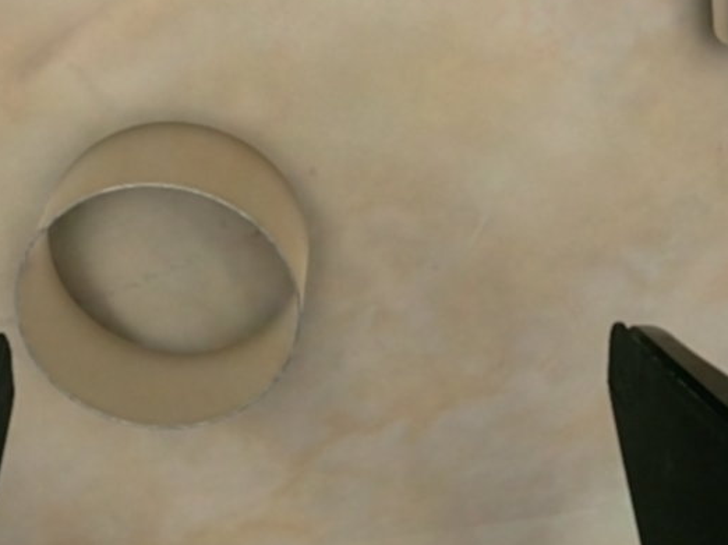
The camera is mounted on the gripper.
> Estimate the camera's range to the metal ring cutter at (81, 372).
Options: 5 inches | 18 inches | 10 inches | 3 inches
10 inches
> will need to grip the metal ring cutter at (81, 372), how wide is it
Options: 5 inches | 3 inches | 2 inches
3 inches
